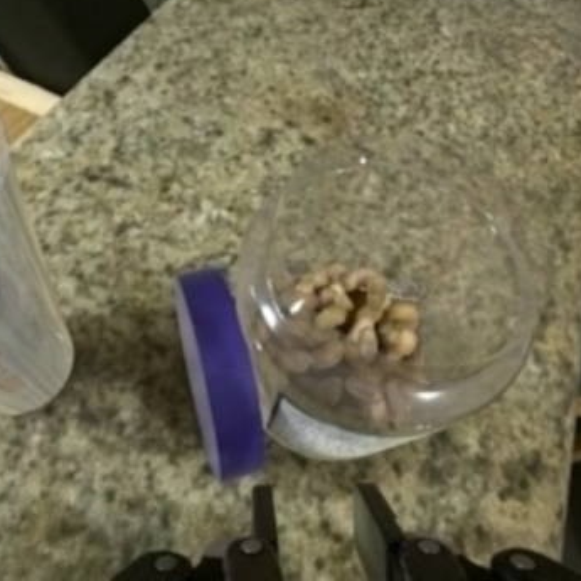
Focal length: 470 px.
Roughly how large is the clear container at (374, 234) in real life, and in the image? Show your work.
True size ≈ 12.4 cm
Edges: (239, 324), (547, 254)
Size in the image = √((547 - 239)² + (324 - 254)²) = 316 px
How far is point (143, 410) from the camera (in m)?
0.301
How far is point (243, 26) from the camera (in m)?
0.512
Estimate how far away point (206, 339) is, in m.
0.207
